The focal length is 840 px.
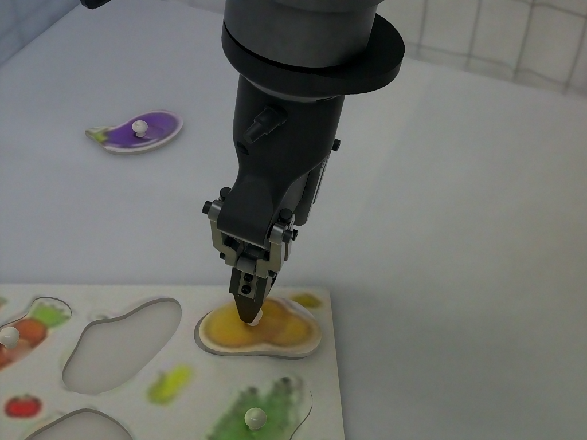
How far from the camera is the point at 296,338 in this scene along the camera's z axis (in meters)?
0.492

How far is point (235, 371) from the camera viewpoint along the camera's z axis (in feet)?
1.572

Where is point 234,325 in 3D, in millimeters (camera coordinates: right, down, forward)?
(-35, 63, 500)

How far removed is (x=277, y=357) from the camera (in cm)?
49.2

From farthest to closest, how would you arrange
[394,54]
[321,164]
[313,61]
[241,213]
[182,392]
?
[182,392], [321,164], [241,213], [394,54], [313,61]

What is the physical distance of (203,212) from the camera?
39.6cm

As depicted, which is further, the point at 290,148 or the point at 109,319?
the point at 109,319

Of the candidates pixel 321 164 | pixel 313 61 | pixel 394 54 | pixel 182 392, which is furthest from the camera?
pixel 182 392

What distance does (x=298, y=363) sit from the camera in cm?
48.5

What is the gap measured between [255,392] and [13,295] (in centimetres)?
16.5

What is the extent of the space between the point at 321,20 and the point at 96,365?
259mm

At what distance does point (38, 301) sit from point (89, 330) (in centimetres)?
3.9

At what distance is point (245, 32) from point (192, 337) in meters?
0.220

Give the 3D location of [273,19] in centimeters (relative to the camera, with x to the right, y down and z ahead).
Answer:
(-0.8, -7.7, 32.2)

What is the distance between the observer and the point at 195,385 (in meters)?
0.471

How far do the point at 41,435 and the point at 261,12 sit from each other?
0.854 ft

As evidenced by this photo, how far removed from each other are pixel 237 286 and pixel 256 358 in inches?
2.05

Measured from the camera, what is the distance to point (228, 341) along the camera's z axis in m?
0.491

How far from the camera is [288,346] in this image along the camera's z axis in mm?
488

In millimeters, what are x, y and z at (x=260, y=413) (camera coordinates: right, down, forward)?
(-17, 103, 446)

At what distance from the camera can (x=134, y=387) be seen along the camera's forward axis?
46.8 centimetres

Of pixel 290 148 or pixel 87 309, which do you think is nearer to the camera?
pixel 290 148
